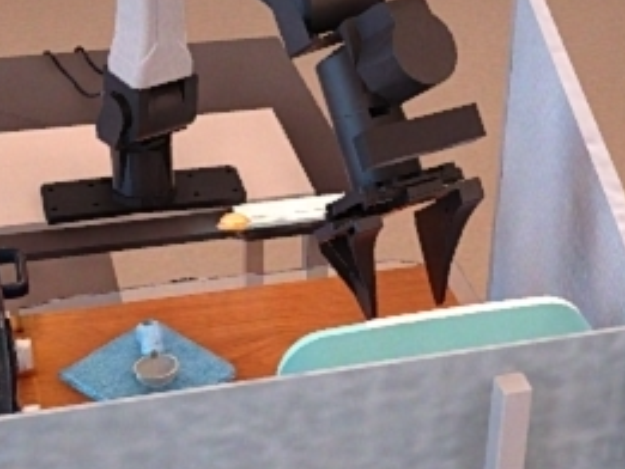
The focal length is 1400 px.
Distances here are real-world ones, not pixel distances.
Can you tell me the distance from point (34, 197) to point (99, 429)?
635 millimetres

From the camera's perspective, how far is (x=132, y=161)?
1.373m

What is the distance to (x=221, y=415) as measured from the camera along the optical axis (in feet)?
2.750

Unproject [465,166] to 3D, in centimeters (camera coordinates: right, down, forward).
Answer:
(33.3, -14.8, 303.4)

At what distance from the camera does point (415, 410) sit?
87.4 cm

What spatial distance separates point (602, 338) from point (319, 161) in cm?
67.3

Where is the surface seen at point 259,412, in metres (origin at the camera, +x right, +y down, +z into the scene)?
(-0.031, 0.106, 0.845)

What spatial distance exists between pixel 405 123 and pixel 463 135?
44 millimetres

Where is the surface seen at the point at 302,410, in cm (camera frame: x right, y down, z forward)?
(-0.5, 10.6, 85.2)

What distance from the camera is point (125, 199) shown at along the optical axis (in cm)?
139.3

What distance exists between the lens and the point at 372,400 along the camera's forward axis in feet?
2.827

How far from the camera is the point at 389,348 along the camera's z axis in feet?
3.104

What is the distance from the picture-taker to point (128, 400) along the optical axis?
817 millimetres

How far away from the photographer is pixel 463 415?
2.908 feet

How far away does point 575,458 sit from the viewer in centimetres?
93.0
